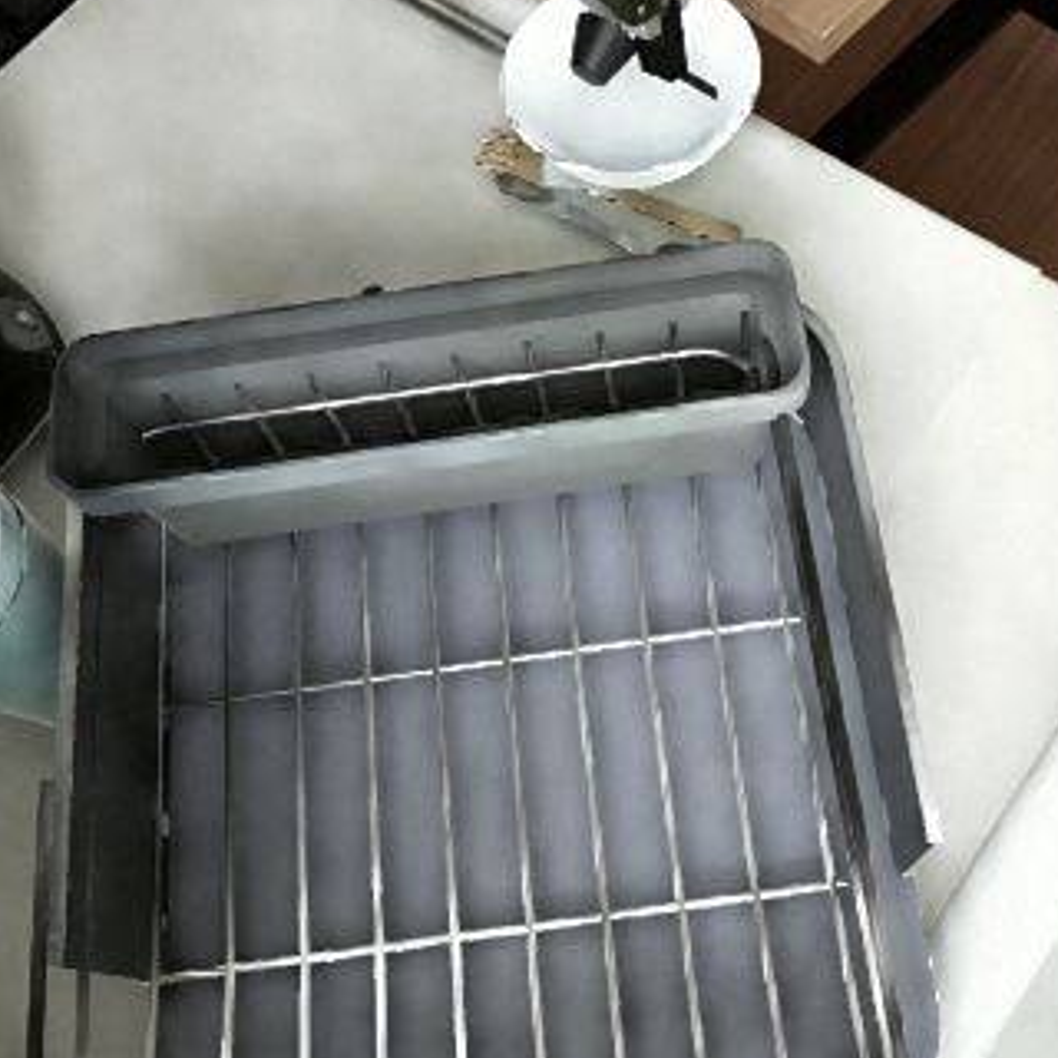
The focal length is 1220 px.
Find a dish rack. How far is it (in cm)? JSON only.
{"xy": [553, 881], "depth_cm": 49.8}
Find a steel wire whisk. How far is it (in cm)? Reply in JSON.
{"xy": [457, 24], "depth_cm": 67.7}
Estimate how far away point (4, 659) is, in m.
0.46
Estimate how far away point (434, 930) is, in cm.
49.4
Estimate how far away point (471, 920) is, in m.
0.49
